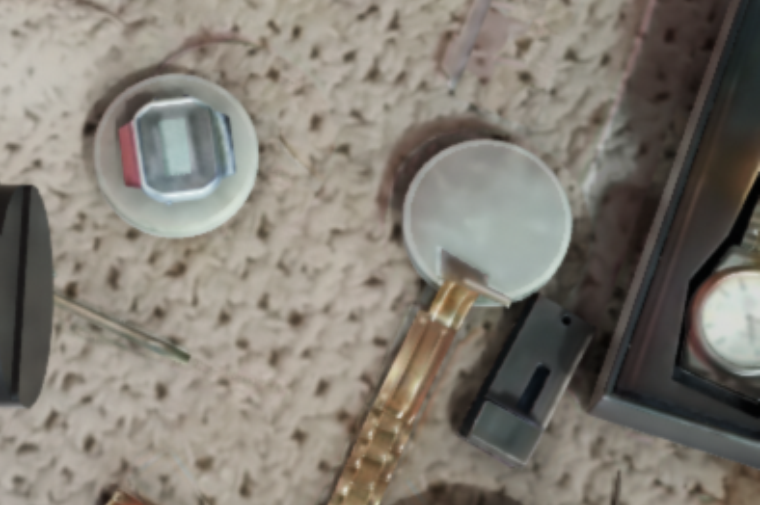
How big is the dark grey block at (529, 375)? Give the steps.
Real size: about 5.6 cm
Endpoints: (488, 454), (566, 308)
Size in pixels = sqrt((566 - 488)^2 + (454 - 308)^2) = 166 px
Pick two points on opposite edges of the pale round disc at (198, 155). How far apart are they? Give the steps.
Real size: about 5.6 cm
Endpoints: (92, 155), (257, 155)
Size in pixels = 257 - 92 = 165 px
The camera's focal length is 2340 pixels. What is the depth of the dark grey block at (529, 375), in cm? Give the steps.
Distance = focal length * real size / size in pixels = 2340 * 5.6 / 166 = 78.9 cm
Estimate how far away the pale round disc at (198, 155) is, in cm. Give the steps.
Distance = focal length * real size / size in pixels = 2340 * 5.6 / 165 = 79.4 cm
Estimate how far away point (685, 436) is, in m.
0.762
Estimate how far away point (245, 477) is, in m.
0.780
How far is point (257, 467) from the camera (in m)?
0.780
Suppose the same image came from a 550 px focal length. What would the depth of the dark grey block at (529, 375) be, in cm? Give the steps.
Distance = focal length * real size / size in pixels = 550 * 5.6 / 166 = 18.6 cm
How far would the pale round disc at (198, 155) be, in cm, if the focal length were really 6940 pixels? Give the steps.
Distance = focal length * real size / size in pixels = 6940 * 5.6 / 165 = 235.5 cm
